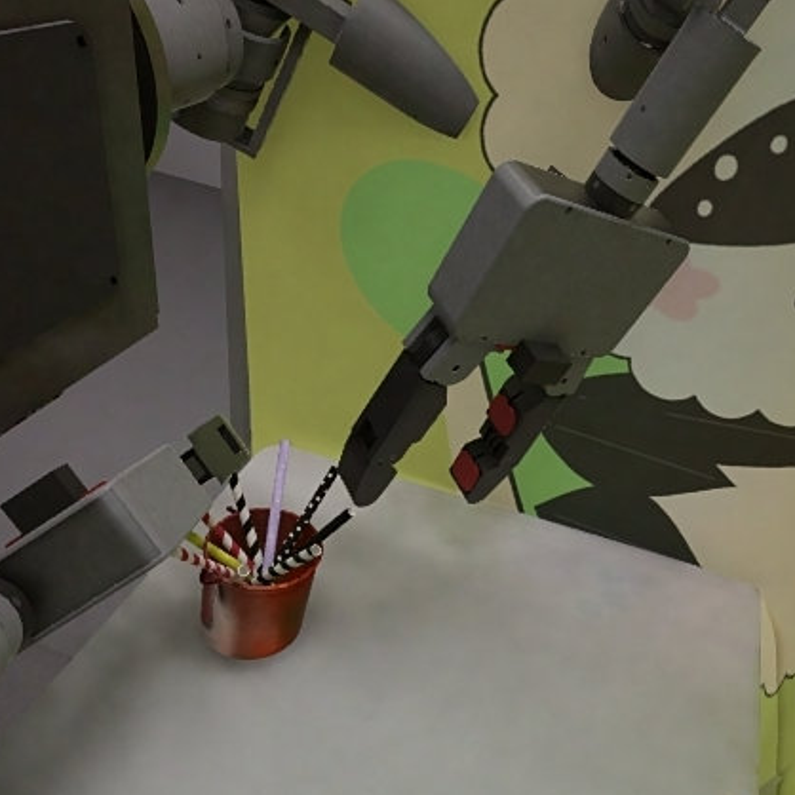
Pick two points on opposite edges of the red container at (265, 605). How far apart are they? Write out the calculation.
Real span ≈ 10.3 cm
Edges: (199, 621), (309, 596)
Span in pixels = √((309 - 199)² + (621 - 596)²) = 113 px
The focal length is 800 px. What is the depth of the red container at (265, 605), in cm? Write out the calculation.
Distance from the camera = focal length · real span / span in pixels = 800 · 10.3 / 113 = 72.9 cm
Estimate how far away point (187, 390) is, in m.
2.351
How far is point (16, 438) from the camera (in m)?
2.091
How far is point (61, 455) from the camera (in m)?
2.061
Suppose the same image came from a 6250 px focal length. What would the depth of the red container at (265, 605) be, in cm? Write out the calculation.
Distance from the camera = focal length · real span / span in pixels = 6250 · 10.3 / 113 = 569.7 cm
